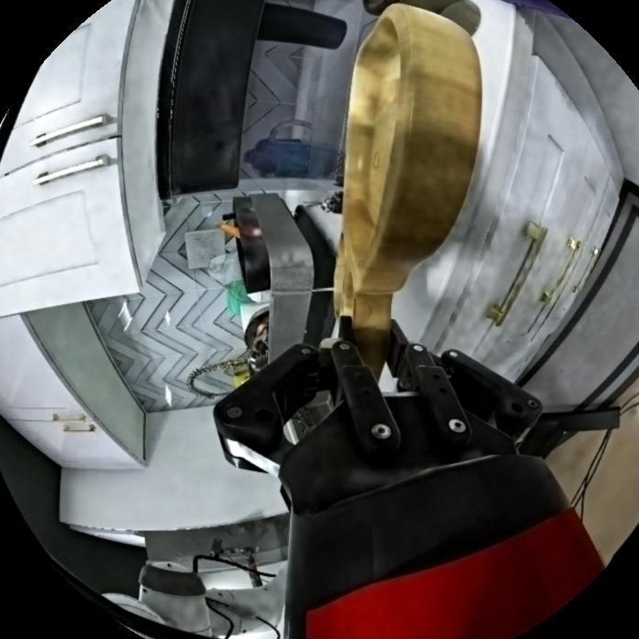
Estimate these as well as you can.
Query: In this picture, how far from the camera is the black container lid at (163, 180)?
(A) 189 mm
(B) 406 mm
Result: A
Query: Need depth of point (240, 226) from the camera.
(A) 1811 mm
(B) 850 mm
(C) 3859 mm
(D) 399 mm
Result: D
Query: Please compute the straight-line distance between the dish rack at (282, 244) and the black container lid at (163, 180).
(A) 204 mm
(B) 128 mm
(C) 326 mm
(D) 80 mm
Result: A
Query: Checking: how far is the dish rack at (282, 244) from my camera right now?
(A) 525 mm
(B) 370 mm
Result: B
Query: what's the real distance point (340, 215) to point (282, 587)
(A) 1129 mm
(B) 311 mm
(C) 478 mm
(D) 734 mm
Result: D
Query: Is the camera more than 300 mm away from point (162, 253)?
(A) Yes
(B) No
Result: A
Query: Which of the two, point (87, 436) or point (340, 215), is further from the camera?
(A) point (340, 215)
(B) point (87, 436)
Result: B
